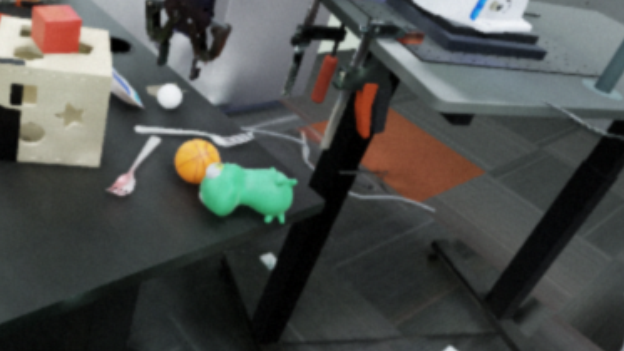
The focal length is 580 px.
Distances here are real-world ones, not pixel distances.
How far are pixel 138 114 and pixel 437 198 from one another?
1.74 meters

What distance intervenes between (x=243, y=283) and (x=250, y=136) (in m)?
0.70

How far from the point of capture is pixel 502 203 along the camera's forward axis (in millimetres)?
2579

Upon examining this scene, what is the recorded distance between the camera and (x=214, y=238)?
2.375 ft

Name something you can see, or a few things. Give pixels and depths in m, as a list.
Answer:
- wooden shape sorter cube [14, 76]: 0.643 m
- green toy [258, 193]: 0.756 m

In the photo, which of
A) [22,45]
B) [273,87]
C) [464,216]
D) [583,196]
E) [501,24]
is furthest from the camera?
[273,87]

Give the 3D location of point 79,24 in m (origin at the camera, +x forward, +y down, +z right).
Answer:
(0.678, -0.187, -0.288)

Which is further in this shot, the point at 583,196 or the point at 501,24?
the point at 583,196

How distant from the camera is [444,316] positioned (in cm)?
187.0

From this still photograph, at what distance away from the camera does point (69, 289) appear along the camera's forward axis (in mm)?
586

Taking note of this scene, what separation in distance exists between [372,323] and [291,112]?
46.98 inches

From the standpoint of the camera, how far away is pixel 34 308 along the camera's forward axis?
555mm

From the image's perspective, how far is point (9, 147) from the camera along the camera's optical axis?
0.70m

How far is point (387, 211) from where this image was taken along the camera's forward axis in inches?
88.35

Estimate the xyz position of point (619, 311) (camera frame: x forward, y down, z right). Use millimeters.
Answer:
(2199, 472, 1066)

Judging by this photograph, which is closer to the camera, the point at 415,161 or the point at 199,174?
the point at 199,174

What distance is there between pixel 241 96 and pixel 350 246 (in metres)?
0.89

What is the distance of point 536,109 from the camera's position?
0.89 metres
